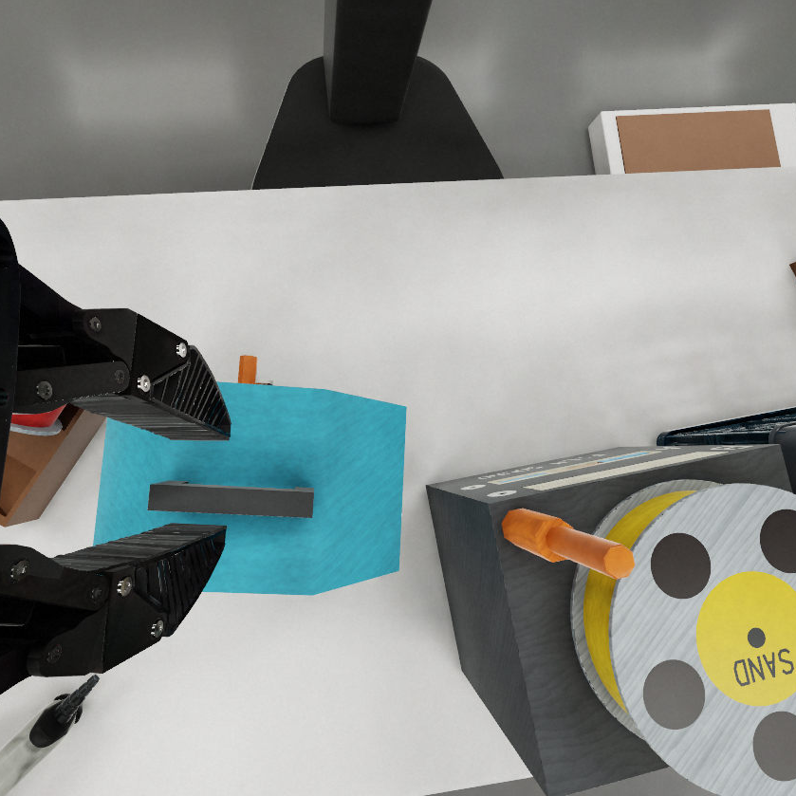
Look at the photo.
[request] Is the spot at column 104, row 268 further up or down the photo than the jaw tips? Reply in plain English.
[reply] In the photo, the spot at column 104, row 268 appears further up.
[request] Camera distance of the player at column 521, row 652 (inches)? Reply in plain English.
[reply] It's 10.9 inches away.
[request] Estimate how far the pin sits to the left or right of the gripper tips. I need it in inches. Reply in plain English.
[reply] Should be 6.6 inches right.
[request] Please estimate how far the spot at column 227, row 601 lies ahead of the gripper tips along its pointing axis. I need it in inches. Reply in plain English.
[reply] 9.5 inches or so.
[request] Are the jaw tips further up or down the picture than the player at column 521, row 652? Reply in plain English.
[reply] The jaw tips are further up in the picture.
